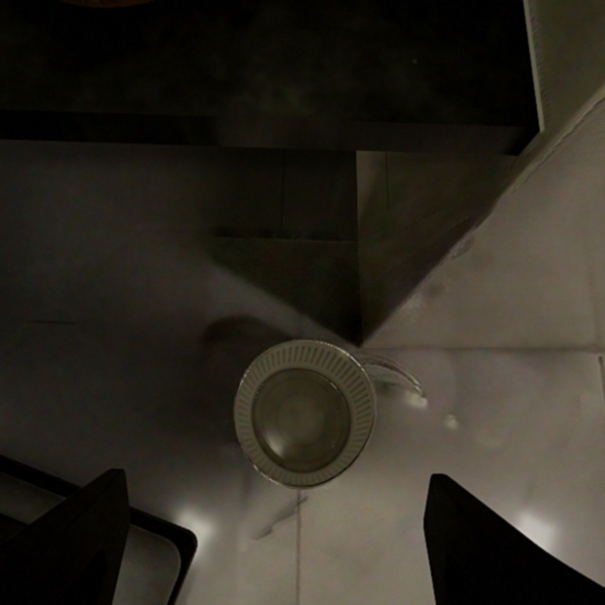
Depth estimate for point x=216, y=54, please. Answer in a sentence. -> It's roughly 336 millimeters from the lens.
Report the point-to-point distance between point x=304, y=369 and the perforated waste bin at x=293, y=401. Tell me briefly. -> Best guess: 65 millimeters.
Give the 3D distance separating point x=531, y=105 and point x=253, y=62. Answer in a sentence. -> That's roughly 175 millimeters.
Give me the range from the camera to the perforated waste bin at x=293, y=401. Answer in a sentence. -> Its depth is about 1020 millimeters.
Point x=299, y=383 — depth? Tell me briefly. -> Close to 1031 millimeters.
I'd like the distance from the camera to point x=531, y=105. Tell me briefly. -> Roughly 336 millimeters.
